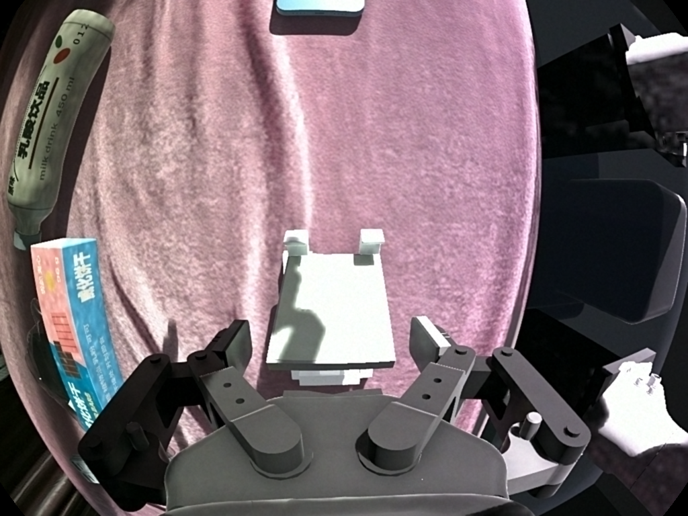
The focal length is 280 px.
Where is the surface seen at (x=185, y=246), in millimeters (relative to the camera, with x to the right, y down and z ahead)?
(-125, -9, 198)

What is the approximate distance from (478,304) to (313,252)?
0.144 metres

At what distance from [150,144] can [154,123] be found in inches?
0.68

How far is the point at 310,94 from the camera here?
18.4 cm

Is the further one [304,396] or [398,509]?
[304,396]

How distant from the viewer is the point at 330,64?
18.0cm

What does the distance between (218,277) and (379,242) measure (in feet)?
0.415

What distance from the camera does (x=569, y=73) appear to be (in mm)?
282

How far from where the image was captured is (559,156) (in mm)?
472

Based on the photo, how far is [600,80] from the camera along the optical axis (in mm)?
224

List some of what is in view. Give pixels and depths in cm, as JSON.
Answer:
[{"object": "white phone stand", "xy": [338, 317], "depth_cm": 14.6}, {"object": "white drink bottle", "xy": [39, 171], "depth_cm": 13.1}]

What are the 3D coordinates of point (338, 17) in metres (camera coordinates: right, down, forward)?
(-0.004, -0.194, 0.171)

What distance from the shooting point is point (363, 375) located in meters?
0.220

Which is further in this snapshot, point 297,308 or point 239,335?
point 297,308

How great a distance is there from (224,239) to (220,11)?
0.662 ft

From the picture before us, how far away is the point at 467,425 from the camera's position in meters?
0.257

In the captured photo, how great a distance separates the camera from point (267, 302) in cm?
21.2

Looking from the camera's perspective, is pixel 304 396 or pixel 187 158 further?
pixel 187 158
